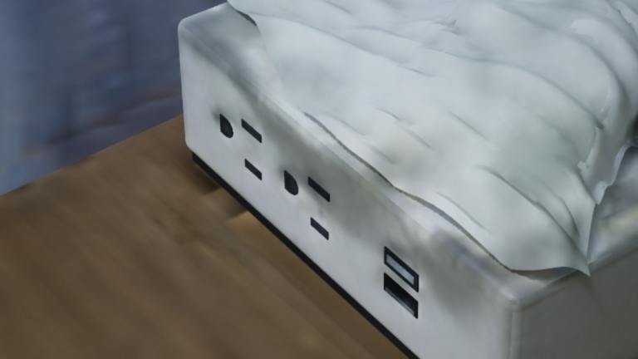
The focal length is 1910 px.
Measured in 3D, the distance from the surface at (440, 152) to the surface at (114, 330) is 3.9 inches.
As the crow flies, the surface at (86, 136) to the surface at (459, 79) is 6.7 inches.
The estimated depth of the surface at (440, 152) from the camera is 17.5 inches.
Of the surface at (114, 330) and the surface at (86, 136), the more distant from the viewpoint is the surface at (86, 136).
The distance from the camera to the surface at (459, 79) is 17.8 inches.
Judging by eye, the surface at (512, 326) is 16.6 inches from the camera.
The z-distance from the camera to the surface at (22, 20) is 22.1 inches.
